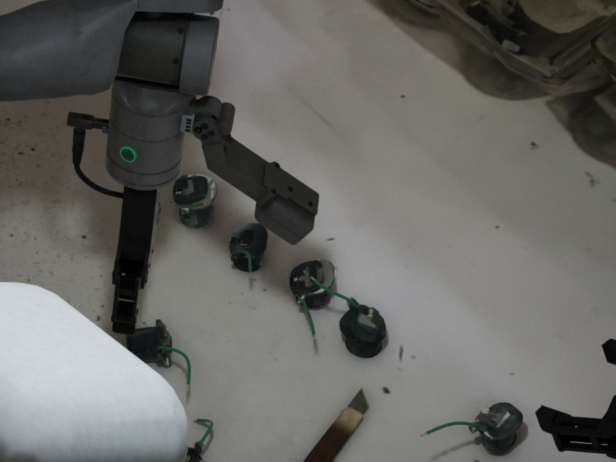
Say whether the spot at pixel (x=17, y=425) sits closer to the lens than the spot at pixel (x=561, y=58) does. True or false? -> true
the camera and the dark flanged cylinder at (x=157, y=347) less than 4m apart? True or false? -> true
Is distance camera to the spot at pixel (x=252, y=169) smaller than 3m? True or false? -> true
